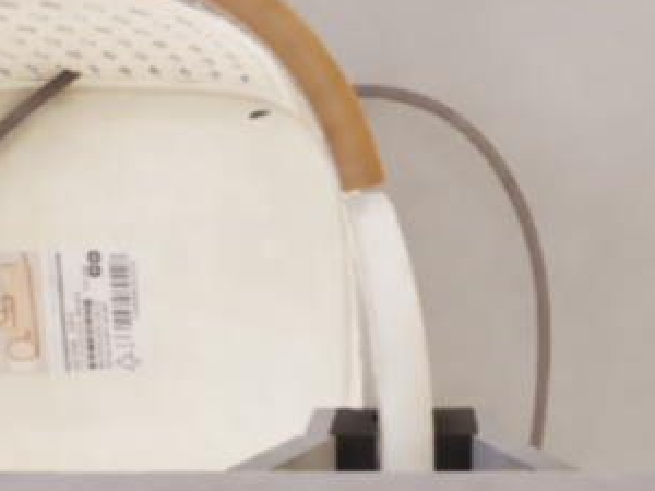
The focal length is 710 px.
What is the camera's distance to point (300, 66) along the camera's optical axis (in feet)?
0.475

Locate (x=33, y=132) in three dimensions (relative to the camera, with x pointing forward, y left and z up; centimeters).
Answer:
(31.1, 12.0, 4.7)

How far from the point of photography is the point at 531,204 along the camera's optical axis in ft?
0.965

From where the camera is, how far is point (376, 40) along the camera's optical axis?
293 mm

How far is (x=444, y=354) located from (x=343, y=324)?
46 mm

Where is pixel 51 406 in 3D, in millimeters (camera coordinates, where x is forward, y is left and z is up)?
(325, 117, -69)

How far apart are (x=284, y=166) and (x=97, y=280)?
0.091 m

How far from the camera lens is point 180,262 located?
0.306 m

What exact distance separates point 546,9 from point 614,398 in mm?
169

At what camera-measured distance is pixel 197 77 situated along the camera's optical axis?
0.285 metres

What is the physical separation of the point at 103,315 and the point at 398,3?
17.9 centimetres

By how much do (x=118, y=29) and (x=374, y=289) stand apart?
0.140m

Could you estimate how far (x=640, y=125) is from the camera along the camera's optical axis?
283 mm

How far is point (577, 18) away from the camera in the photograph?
280mm

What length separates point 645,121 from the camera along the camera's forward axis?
28.3 cm

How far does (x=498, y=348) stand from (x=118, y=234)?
0.167 m

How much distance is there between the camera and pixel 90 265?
1.020 ft

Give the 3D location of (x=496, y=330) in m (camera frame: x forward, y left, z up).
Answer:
(0.304, -0.073, -0.037)
